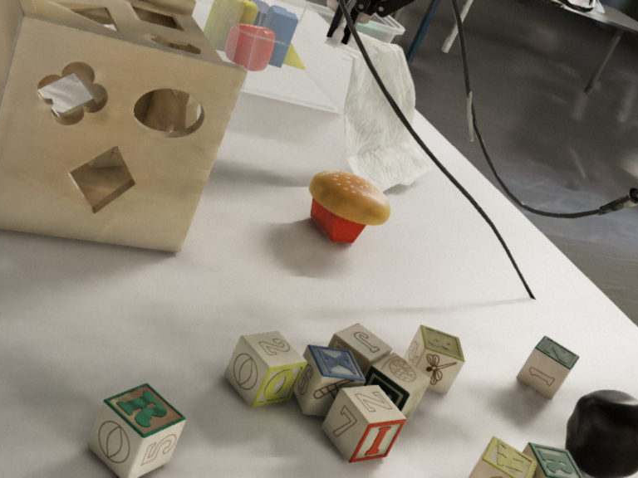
Give me the depth of the point at (17,65). Report lengths in inches. Answer: Looks like 21.3 inches.
How much extra depth does the point at (507,309) have over the pale letter block at (359,431) in inches? Answer: by 10.5 inches
Which object lies further away from the lens, the point at (553,390) or the point at (525,272)? Answer: I think the point at (525,272).
How far is the wooden shape sorter box at (147,193) from where the picture was taken in inches? Answer: That's 24.4 inches.
